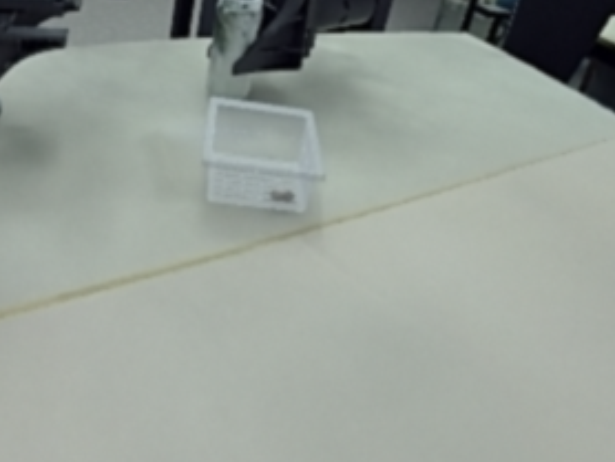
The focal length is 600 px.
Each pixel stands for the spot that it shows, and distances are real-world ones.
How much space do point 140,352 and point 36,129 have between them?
0.917ft

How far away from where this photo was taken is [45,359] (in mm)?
325

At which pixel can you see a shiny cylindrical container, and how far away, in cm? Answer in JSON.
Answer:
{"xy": [228, 34], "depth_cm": 59.6}

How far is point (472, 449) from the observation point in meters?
0.332

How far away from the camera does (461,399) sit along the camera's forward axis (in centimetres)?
36.4

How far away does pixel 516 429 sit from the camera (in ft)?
1.142

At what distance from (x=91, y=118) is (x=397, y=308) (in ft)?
1.122

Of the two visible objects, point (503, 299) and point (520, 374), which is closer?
point (520, 374)

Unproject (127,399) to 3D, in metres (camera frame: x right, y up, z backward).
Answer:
(-0.101, -0.094, -0.318)

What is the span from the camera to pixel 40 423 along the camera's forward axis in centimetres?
29.1

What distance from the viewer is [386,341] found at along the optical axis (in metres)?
0.396

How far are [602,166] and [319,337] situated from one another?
515 mm

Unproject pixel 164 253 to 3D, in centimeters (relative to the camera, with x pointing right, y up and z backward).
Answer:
(-10.2, -1.7, -42.4)

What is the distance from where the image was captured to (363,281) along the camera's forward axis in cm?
44.2

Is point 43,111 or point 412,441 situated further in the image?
point 43,111

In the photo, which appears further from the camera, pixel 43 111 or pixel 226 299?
pixel 43 111

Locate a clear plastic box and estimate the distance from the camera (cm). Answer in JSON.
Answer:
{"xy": [282, 158], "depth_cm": 55.6}

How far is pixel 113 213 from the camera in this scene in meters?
0.447

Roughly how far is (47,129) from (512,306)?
0.433 meters
